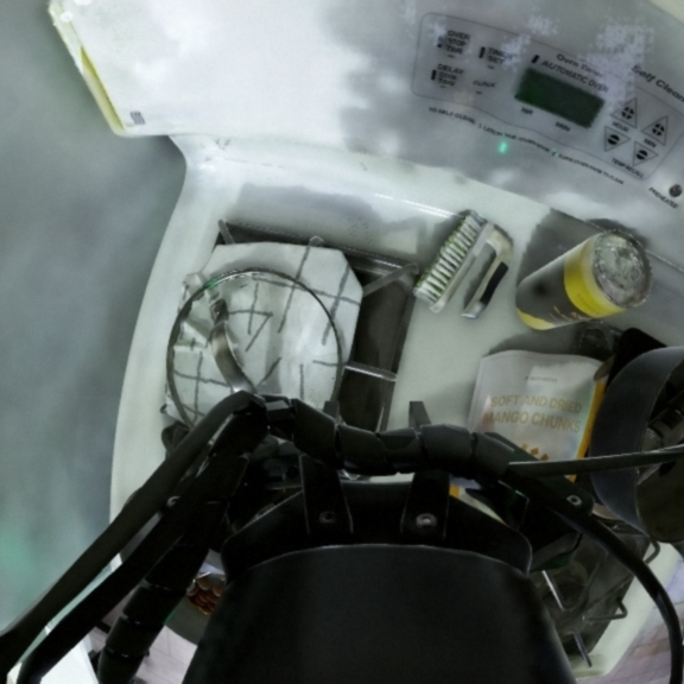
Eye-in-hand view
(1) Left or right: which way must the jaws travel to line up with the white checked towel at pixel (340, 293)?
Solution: Confirmed: left.
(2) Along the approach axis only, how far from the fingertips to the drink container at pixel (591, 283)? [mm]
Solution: Roughly 25 millimeters.
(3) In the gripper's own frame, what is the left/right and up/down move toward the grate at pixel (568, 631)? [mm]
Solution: The gripper should go 228 millimeters right and 311 millimeters down.
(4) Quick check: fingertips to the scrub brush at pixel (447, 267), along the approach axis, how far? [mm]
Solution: About 142 millimeters, forward only.
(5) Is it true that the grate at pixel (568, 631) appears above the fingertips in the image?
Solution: No.
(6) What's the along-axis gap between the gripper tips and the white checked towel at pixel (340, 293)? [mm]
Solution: Around 122 millimeters to go.
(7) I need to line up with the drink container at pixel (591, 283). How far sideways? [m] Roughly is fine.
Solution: From here, 0.14 meters right.
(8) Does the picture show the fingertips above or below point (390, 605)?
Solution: The fingertips appear above point (390, 605) in the picture.
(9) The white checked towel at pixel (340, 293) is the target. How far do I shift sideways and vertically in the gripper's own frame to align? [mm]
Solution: To center the white checked towel at pixel (340, 293) on the tool axis, the gripper moves 28 millimeters left and 53 millimeters up.
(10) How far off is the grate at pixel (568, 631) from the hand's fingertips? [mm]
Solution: roughly 386 millimeters
